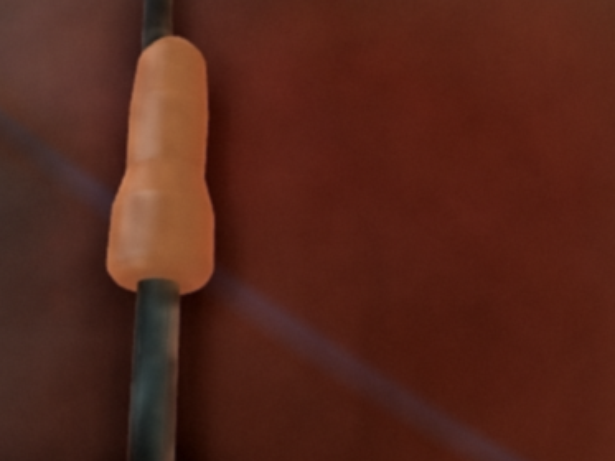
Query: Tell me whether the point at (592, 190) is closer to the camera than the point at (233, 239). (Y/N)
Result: N
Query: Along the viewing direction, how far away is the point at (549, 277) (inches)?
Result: The depth at the point at (549, 277) is 3.6 inches.
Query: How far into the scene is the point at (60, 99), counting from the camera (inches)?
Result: Along the camera's viewing axis, the point at (60, 99) is 3.3 inches out.
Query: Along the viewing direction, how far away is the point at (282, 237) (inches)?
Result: In camera coordinates, the point at (282, 237) has a depth of 3.3 inches.
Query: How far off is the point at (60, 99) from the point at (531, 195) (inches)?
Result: In the real scene, the point at (531, 195) and the point at (60, 99) are separated by 3.7 inches, point to point.
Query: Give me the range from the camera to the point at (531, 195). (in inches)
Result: The point at (531, 195) has a depth from the camera of 3.8 inches.
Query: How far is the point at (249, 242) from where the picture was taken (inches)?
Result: The point at (249, 242) has a depth from the camera of 3.2 inches.
